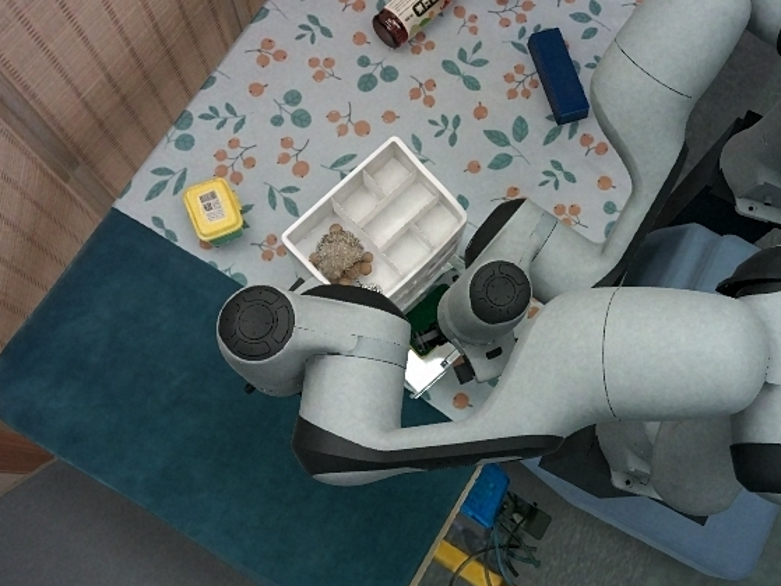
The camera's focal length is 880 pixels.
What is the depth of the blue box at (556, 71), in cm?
151.0
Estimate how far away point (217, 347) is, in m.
1.391
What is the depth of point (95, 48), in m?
1.574
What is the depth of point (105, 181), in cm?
189.4
